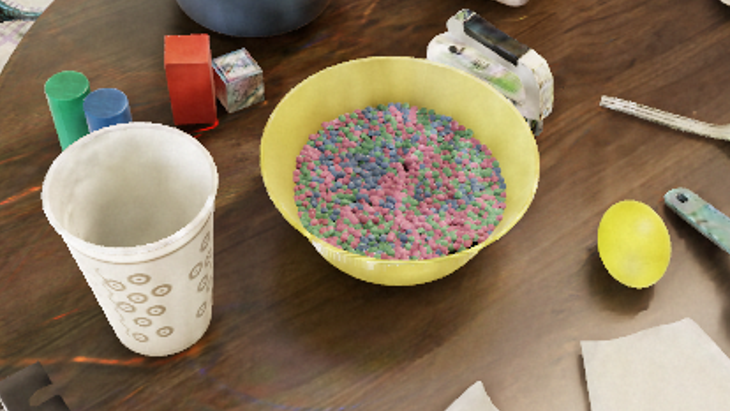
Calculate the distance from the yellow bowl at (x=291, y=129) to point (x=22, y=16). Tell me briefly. approx 1193 millimeters
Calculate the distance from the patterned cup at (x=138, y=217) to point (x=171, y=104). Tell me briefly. approx 134 millimeters
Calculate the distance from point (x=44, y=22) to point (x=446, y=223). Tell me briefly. approx 375 millimeters
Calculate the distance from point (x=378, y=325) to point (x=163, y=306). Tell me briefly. approx 138 millimeters
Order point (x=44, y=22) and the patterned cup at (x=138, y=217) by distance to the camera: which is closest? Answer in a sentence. It's the patterned cup at (x=138, y=217).
